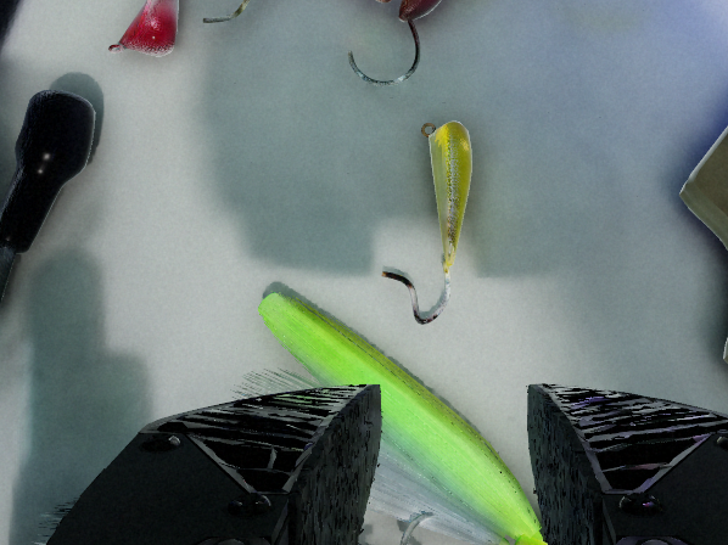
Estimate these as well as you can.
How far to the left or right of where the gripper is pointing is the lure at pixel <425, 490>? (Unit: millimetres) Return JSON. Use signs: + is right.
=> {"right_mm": -7}
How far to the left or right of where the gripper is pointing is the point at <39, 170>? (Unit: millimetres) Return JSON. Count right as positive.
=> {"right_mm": -114}
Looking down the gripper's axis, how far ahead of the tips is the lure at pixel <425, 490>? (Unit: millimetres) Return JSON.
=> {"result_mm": 35}
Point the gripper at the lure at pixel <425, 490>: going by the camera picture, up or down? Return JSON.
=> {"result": "down"}
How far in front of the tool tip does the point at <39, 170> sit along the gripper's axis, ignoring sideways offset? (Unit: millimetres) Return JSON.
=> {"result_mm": 79}
